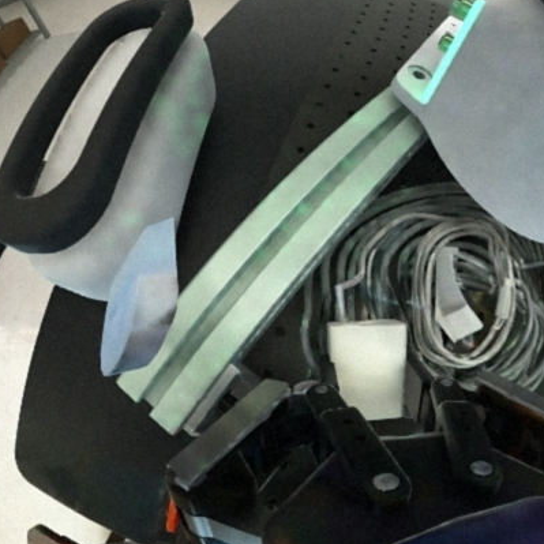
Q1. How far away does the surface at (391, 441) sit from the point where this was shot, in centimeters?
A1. 8.3 cm

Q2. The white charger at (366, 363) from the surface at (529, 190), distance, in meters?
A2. 0.123 m

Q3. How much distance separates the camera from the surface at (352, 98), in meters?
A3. 0.239 m

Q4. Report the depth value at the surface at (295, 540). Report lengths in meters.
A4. 0.052 m

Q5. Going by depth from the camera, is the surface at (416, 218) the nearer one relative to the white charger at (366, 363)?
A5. No

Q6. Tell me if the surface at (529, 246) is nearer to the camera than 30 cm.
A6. Yes

